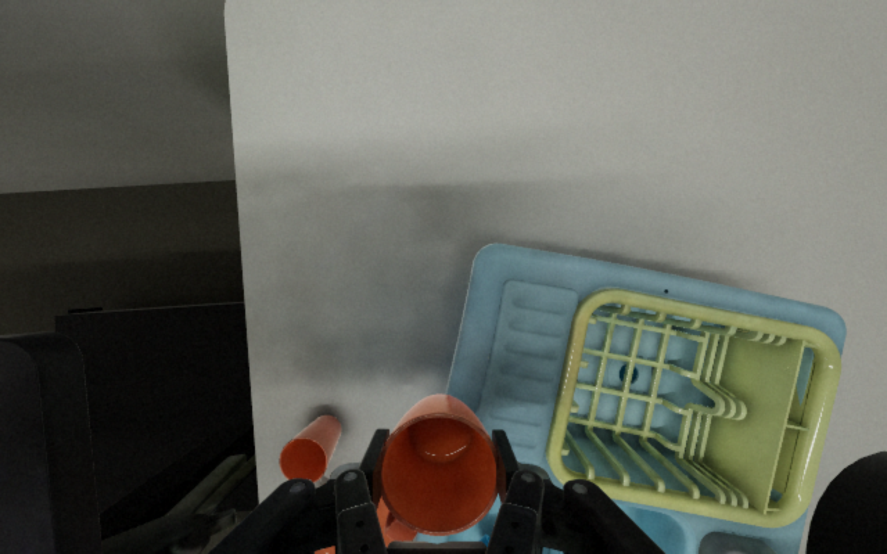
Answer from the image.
**Question:** Please tell me the depth of the yellow-green dish rack at column 742, row 417 as seen from the camera. No need to be exact.
**Answer:** 22 cm

**Question:** Is the yellow-green dish rack at column 742, row 417 leftwards compared to the claw? Return a boolean.
**Answer:** false

